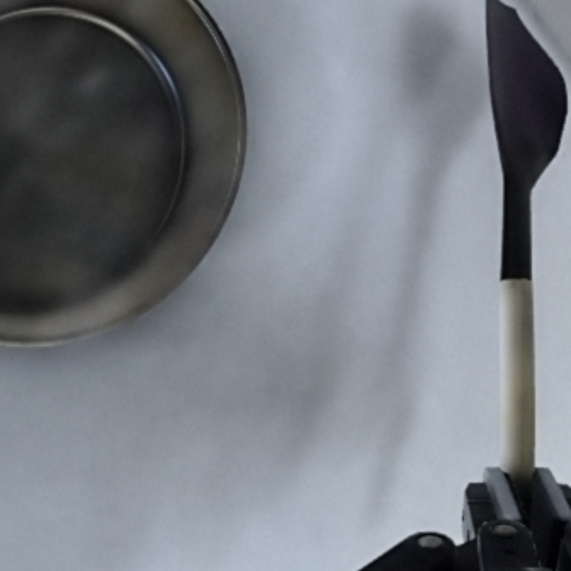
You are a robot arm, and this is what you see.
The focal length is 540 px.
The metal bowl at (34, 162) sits 0.13 m from the camera.
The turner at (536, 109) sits 0.18 m from the camera.
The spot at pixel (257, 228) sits 0.17 m from the camera.
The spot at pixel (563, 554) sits 0.10 m from the camera.
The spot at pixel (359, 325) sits 0.19 m from the camera.
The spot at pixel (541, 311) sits 0.26 m from the camera.
